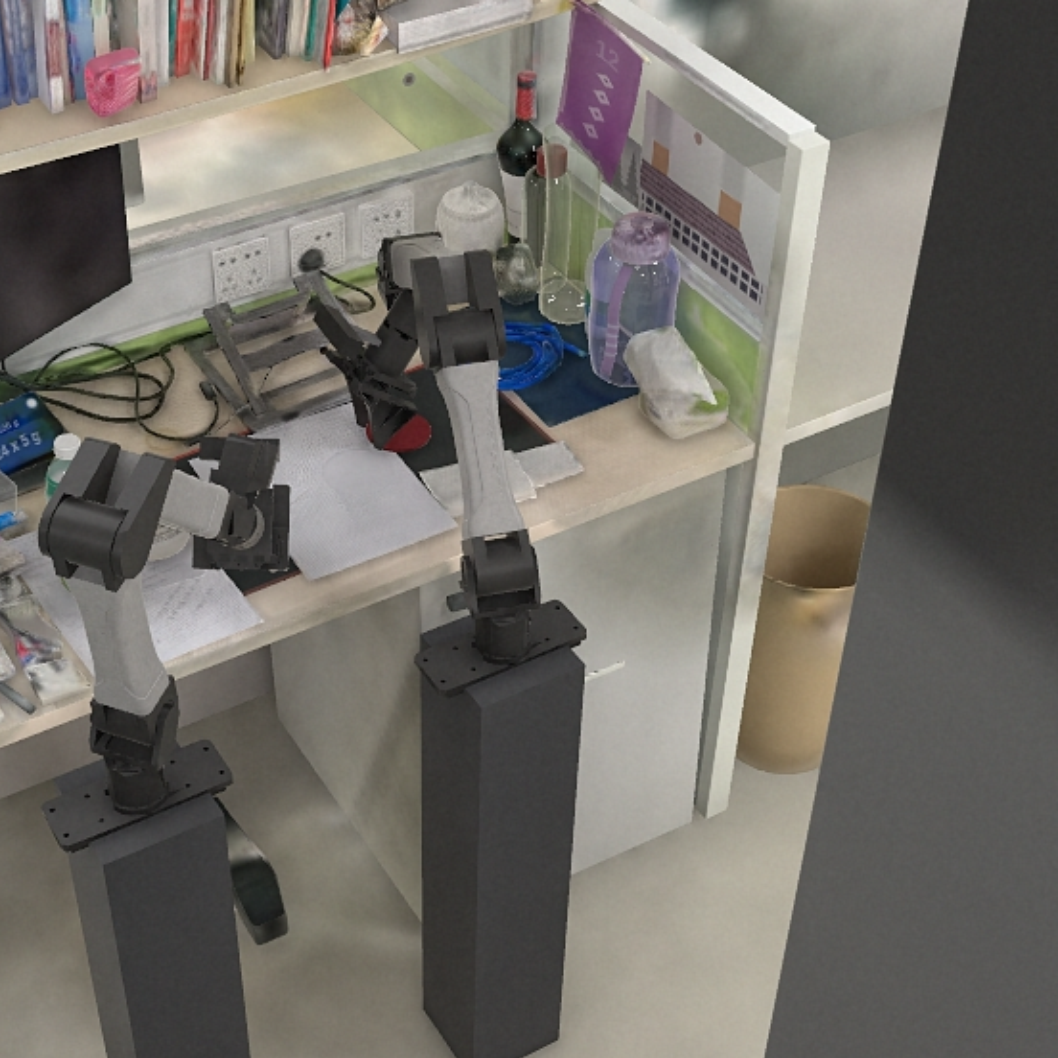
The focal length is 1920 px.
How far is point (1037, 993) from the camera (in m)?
1.24
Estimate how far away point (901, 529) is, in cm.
120.5
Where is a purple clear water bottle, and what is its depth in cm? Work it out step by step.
Pixel: (631, 305)
Endpoints: (590, 309), (674, 319)
Apparent size = √((674 − 590)² + (319 − 309)²) = 85 px
True size ≈ 11.2 cm
Depth = focal length × true size ÷ apparent size = 1920 × 11.2 ÷ 85 = 253.0 cm
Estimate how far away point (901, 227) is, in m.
2.92
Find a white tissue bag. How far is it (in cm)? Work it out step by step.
Pixel: (698, 395)
Endpoints: (631, 337), (707, 429)
Apparent size = √((707 − 631)² + (429 − 337)²) = 119 px
True size ≈ 15.8 cm
Depth = focal length × true size ÷ apparent size = 1920 × 15.8 ÷ 119 = 254.9 cm
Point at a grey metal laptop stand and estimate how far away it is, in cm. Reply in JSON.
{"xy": [273, 355], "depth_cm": 261.4}
